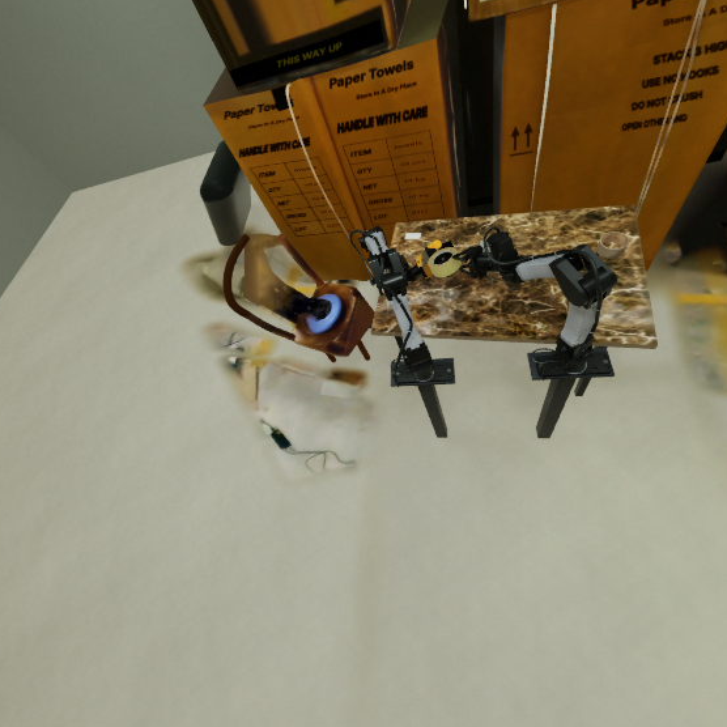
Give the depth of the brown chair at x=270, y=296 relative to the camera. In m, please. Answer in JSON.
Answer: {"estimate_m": 2.04}
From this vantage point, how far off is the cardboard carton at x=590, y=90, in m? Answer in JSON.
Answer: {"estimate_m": 1.28}
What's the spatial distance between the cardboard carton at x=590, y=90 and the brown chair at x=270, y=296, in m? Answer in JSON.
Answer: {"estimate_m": 1.62}
